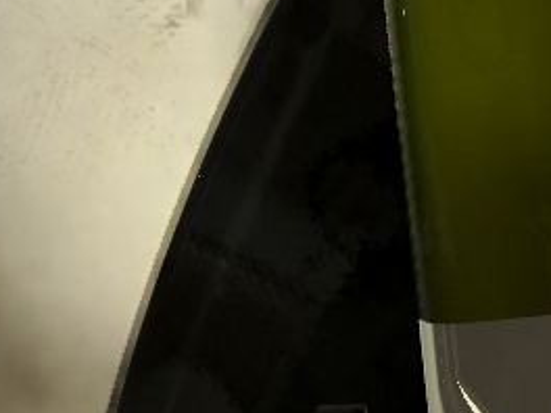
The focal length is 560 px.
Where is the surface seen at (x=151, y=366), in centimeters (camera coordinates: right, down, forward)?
(-4.4, 5.3, 18.5)

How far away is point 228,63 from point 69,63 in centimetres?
6.2

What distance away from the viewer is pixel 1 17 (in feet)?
0.657

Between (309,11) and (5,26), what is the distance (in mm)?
123

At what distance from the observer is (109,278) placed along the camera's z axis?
18.7cm

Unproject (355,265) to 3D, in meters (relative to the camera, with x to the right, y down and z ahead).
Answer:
(0.023, 0.017, 0.162)

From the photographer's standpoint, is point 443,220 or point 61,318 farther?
point 61,318

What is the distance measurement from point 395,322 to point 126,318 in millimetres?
91

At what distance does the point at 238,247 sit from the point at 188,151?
34 mm

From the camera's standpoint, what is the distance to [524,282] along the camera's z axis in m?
0.094

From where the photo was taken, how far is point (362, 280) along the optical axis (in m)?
0.161

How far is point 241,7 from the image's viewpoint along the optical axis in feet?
0.552

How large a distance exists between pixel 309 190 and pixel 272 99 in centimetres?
3.0

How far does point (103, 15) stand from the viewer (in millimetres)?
184

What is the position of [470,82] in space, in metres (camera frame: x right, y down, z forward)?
(0.034, -0.023, 0.096)

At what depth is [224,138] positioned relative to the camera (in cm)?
17.3

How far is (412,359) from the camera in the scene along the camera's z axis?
0.158 m

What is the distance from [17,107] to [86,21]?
0.136 ft

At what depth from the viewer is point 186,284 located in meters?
0.179
